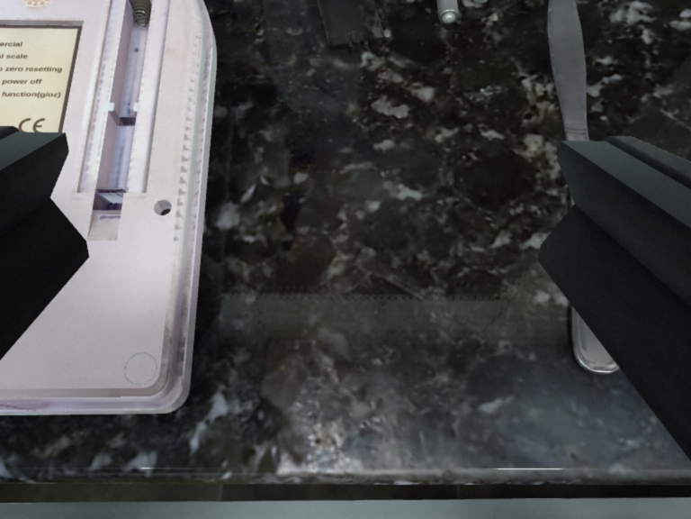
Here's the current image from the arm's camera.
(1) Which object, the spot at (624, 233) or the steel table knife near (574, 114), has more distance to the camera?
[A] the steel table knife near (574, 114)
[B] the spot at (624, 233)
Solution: [A]
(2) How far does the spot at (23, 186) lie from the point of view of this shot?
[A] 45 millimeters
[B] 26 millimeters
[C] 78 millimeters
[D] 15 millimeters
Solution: [C]
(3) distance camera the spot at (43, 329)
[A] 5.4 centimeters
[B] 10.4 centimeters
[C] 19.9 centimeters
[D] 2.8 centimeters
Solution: [C]
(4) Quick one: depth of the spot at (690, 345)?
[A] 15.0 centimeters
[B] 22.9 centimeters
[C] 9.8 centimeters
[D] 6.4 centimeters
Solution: [D]
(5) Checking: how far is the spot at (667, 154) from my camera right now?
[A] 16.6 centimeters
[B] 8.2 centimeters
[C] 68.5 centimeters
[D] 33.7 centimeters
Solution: [B]
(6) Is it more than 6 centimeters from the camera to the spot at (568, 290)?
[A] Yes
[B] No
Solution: [A]
